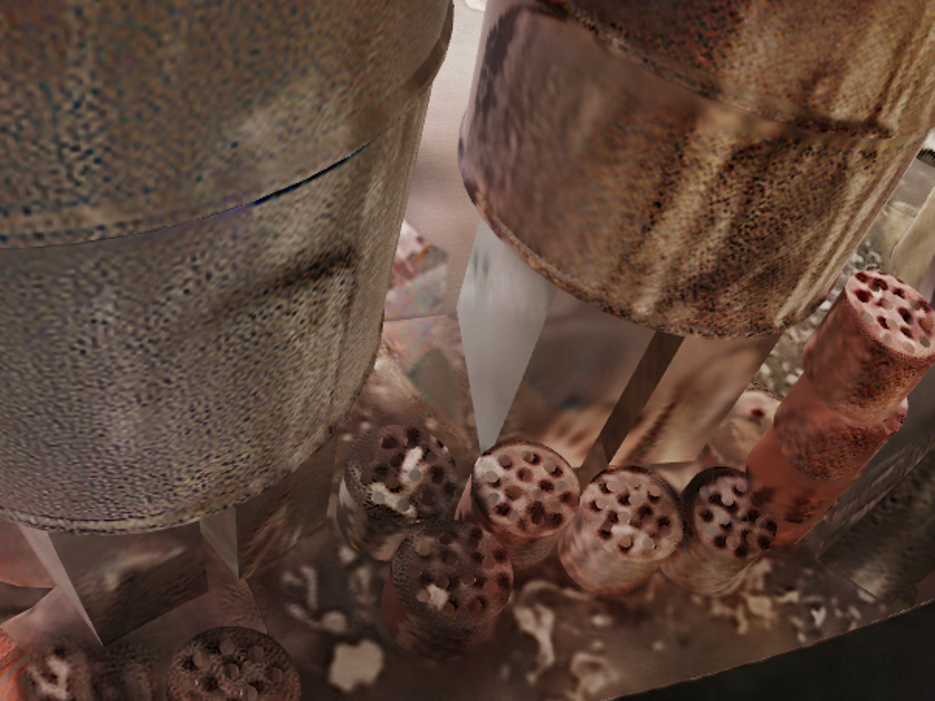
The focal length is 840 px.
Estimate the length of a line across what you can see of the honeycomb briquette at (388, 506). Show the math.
Physical span ≈ 12.7 cm
Edge pixels: (372, 558), (415, 428)
Apparent span = sqrt((415 - 372)^2 + (558 - 428)^2) = 137 px
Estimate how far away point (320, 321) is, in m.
0.38
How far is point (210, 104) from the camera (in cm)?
24.9
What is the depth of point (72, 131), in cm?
23.5
